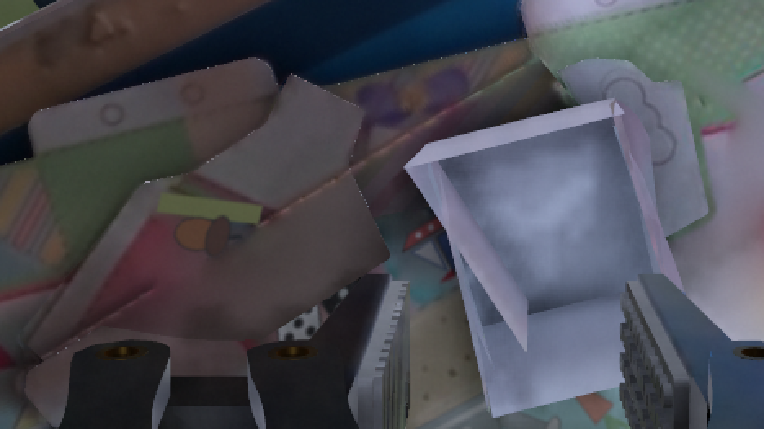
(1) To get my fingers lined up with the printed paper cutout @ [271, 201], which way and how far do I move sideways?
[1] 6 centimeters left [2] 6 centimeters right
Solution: [1] 6 centimeters left
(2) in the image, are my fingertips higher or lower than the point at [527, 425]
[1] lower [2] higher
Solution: [2] higher
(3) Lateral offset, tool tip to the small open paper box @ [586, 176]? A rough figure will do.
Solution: 2 centimeters right
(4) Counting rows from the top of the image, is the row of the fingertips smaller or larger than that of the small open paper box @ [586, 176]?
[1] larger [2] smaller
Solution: [1] larger
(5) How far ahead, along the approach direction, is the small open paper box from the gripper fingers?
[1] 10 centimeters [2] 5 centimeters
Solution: [1] 10 centimeters
